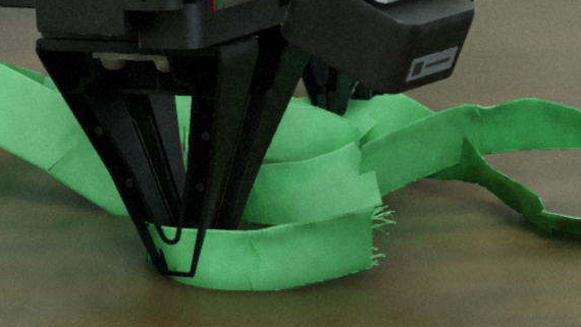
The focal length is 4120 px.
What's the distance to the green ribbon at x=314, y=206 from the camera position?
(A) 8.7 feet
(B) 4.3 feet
B
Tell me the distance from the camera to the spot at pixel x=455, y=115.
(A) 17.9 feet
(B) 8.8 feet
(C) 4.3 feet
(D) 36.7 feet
C
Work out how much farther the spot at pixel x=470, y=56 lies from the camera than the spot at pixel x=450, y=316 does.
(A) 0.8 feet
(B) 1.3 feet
A
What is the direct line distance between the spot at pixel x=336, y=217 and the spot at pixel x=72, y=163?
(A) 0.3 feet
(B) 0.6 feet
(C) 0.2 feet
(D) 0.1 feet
A
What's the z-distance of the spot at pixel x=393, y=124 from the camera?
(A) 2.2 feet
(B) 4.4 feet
B
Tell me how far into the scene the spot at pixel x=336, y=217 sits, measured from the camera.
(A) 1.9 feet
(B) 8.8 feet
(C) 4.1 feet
C
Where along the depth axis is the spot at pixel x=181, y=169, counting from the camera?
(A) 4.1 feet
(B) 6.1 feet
A
